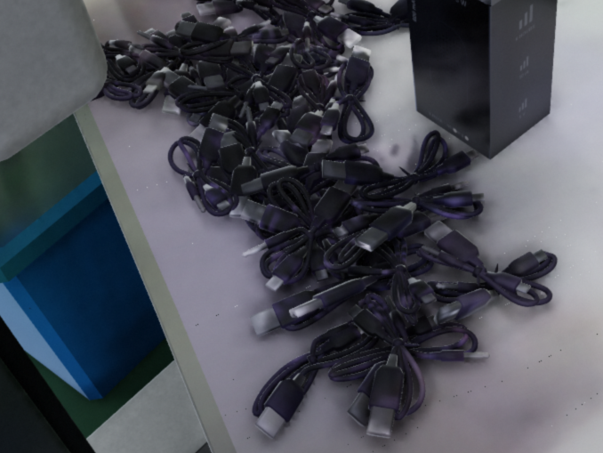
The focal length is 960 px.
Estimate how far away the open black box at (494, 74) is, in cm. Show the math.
True size ≈ 8.7 cm
Opposite edges: (412, 74), (552, 74)
Apparent size = 552 − 412 = 140 px
Distance from the camera = focal length × true size / apparent size = 960 × 8.7 / 140 = 59.7 cm
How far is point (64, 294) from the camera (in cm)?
121.7
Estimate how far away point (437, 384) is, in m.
0.499
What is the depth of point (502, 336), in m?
0.514
